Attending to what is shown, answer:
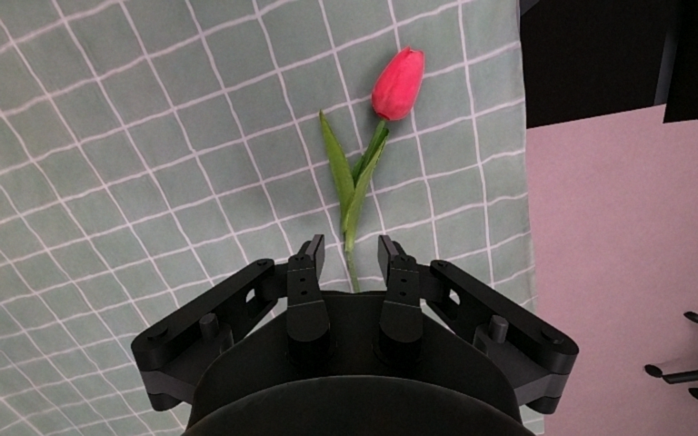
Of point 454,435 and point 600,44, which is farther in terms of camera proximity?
point 600,44

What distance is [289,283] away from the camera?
8.1 centimetres

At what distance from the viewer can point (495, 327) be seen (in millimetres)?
70

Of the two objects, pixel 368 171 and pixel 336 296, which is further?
pixel 368 171

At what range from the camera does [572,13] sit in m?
0.210

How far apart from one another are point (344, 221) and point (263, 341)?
125 mm

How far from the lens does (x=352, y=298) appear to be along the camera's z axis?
82 mm

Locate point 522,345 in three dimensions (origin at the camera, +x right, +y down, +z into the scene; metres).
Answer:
(0.056, 0.041, 0.066)

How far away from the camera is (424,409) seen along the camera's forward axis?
24 millimetres

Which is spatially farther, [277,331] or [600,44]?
[600,44]

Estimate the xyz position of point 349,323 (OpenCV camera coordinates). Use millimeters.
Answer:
(0, 36, 69)

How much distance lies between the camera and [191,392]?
0.058m

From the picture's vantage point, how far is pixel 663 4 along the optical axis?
153mm

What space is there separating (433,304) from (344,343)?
0.065m

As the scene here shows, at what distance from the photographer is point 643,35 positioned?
0.542ft

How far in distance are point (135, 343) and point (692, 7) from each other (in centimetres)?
37.2

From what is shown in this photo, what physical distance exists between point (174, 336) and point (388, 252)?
0.100m

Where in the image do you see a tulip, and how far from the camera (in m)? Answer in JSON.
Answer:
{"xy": [397, 92], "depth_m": 0.137}
